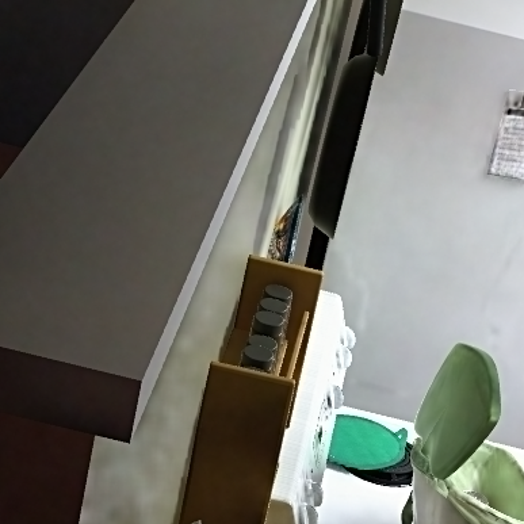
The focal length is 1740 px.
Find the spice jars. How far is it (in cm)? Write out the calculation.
Pixel: (257, 352)
Opposite edges: (251, 323), (285, 333)
Size in the image = sqrt((285 - 251)**2 + (333 - 323)**2) = 35 px
Physical size ~ 4.6 cm
Depth = focal length * physical size / size in the image = 1740 * 4.6 / 35 = 228.7 cm
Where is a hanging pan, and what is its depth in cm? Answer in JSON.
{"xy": [356, 99], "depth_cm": 239.9}
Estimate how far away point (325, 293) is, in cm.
341.8
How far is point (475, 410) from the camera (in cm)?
285.8
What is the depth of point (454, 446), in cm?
287.2
